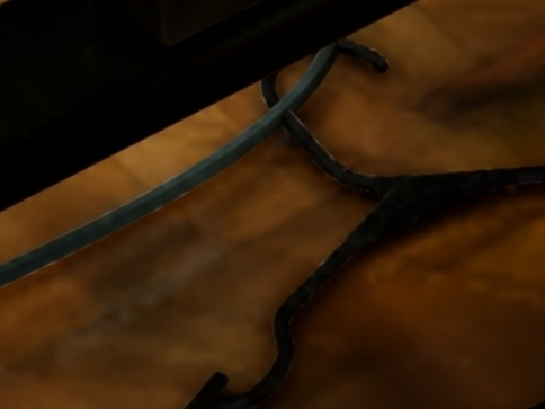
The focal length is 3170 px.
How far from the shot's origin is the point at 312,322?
1.23m

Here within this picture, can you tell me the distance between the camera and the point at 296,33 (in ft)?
3.79

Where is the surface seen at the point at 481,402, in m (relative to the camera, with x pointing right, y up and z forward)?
(0.079, -0.074, 1.190)

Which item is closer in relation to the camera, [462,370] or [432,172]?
[462,370]

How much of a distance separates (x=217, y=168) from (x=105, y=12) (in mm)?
152

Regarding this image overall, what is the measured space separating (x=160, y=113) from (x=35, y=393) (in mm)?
137

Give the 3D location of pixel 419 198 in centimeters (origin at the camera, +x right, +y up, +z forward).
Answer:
(5.9, 0.2, 126.6)

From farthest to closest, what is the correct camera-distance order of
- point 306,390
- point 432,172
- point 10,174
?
point 432,172 → point 306,390 → point 10,174

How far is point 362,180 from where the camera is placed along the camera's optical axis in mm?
1274

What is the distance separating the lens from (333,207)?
1274mm

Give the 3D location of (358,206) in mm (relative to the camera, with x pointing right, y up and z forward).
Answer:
(35, -1, 1273)

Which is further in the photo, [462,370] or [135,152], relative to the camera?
[135,152]

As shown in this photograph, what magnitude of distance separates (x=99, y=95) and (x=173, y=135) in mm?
195

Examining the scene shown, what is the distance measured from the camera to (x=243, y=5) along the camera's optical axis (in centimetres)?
114.4

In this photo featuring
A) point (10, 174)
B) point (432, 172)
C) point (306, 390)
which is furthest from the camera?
point (432, 172)

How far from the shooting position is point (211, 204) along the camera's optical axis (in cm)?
127.9

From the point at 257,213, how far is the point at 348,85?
8.6 cm

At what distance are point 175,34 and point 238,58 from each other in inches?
1.06

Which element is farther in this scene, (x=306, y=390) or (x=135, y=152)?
(x=135, y=152)

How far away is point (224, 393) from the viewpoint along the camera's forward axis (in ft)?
3.94

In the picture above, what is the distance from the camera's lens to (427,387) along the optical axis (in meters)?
1.20

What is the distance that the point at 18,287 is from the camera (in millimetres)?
1250
